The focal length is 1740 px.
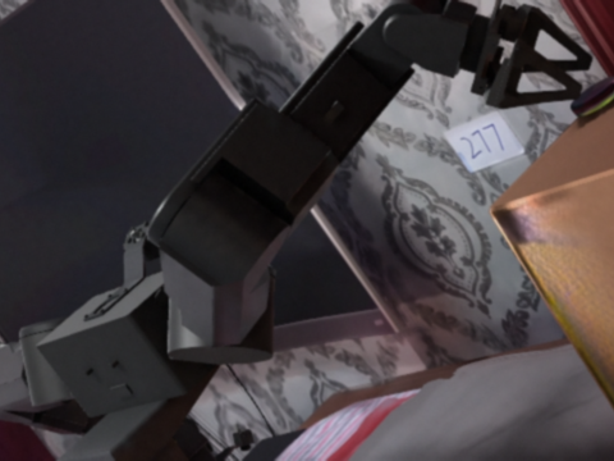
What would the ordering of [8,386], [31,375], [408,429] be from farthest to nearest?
[408,429] → [8,386] → [31,375]

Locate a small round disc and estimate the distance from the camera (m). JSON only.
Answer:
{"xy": [604, 90], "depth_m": 1.685}

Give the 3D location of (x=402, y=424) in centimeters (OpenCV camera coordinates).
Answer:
(15.1, 30.7, 275.1)

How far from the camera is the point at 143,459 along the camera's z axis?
2036mm

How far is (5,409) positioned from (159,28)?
631 mm

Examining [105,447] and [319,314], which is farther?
[319,314]

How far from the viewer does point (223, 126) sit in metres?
2.753

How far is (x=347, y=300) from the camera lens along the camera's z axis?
2821mm

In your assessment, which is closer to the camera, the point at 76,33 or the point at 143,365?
the point at 143,365

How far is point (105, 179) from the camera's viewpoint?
3163 millimetres

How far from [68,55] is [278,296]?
0.547 m

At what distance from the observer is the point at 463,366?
9.143ft

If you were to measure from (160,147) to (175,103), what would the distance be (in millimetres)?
156

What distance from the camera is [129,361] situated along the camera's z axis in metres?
2.068

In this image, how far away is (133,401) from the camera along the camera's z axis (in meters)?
2.124

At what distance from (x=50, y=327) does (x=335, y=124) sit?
717mm

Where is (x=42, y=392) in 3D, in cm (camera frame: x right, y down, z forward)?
(-34.4, 21.1, 226.5)

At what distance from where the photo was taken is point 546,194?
5.097ft
